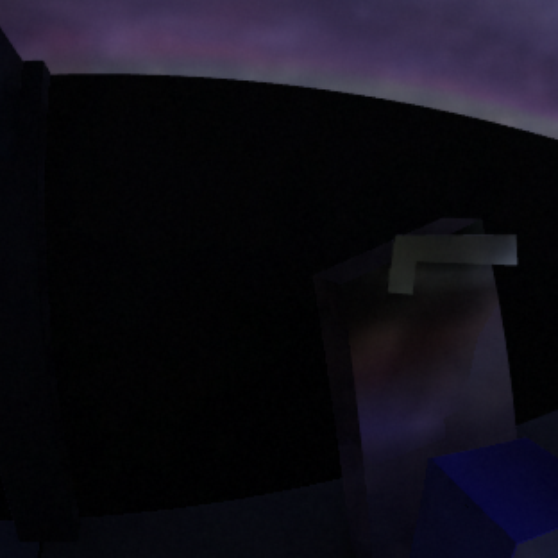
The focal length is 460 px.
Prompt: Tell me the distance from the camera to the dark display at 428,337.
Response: 19.9 centimetres or so.

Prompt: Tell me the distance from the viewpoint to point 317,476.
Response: 31.9 centimetres from the camera.

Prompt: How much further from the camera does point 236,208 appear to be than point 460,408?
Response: 6.0 centimetres more distance.

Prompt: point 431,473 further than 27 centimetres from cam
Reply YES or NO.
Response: NO

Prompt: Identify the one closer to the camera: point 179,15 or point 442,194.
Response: It looks like point 179,15 is nearer.

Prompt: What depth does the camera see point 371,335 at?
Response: Roughly 18.9 centimetres from the viewpoint.

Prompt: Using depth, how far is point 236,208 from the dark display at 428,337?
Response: It comes to 13.6 centimetres.

